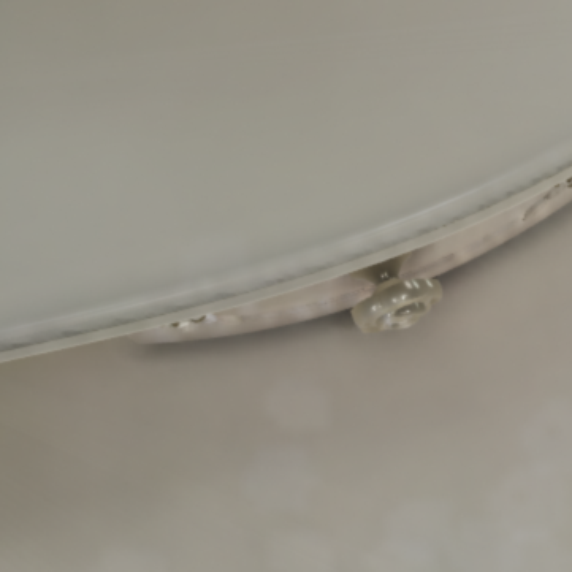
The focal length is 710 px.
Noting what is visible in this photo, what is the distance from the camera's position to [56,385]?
0.837 ft

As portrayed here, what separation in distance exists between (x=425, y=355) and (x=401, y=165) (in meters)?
0.092

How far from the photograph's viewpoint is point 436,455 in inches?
8.91

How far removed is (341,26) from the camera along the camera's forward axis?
17.7cm

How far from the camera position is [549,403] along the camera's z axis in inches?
8.88

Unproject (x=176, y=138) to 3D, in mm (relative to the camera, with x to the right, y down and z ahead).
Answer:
(-25, -34, 175)

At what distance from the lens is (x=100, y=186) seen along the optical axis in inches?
6.86

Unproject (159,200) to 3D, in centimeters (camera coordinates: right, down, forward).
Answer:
(-2.9, -1.9, 17.1)

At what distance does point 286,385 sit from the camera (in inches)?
9.52

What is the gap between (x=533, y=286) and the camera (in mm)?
239

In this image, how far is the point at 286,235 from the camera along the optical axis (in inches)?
6.42

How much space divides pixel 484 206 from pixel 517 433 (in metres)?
0.096

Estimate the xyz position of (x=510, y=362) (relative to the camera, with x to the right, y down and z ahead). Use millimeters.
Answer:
(76, 26, 232)

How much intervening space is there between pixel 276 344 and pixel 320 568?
3.00 inches

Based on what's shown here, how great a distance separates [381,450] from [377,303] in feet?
0.201

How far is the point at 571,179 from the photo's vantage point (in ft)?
0.677

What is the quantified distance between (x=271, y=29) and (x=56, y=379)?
0.472 feet
